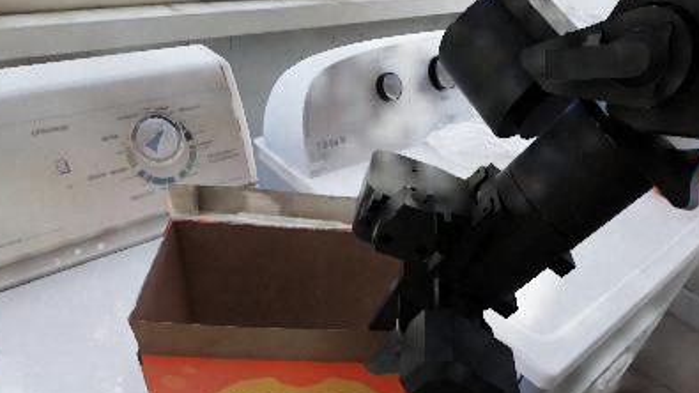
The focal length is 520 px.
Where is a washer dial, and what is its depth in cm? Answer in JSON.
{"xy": [151, 137], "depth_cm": 67.6}
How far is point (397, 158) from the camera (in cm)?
28.5
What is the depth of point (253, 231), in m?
0.408
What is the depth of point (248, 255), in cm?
42.3
